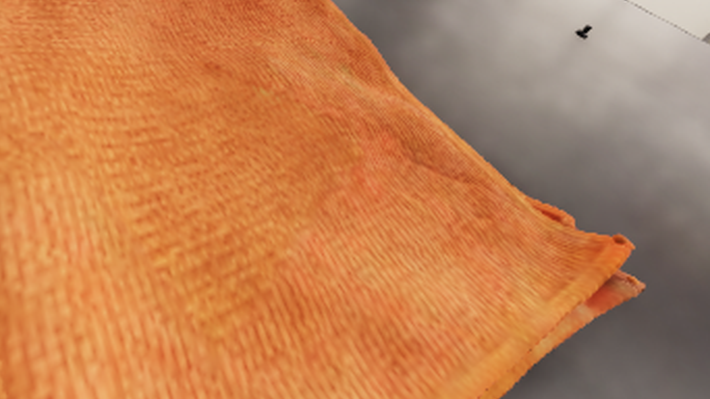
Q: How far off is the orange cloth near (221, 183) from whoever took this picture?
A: About 9.4 centimeters.
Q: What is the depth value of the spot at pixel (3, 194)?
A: About 6.0 centimeters.
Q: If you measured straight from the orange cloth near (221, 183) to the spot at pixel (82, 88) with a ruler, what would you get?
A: About 3.8 centimeters.
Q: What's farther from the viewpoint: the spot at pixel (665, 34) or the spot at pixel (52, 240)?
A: The spot at pixel (665, 34).
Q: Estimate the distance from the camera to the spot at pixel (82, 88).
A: About 8.3 centimeters.
